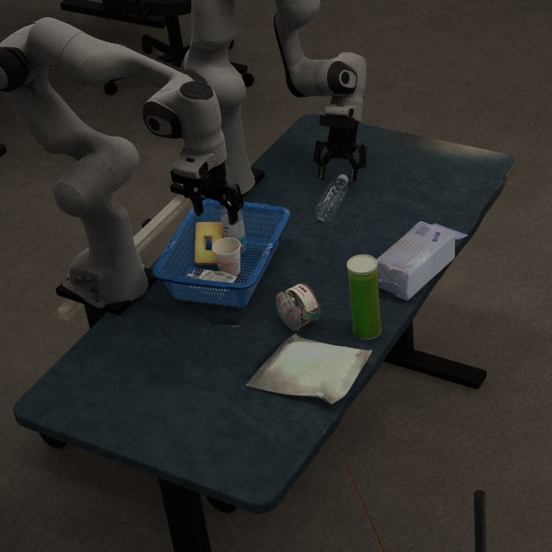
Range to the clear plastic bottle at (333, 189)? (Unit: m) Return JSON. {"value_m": 3.53}
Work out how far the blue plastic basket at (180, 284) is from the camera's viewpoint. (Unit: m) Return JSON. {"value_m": 3.20}
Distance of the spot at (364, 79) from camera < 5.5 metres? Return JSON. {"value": true}
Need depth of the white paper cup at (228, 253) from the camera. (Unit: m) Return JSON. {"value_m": 3.37}
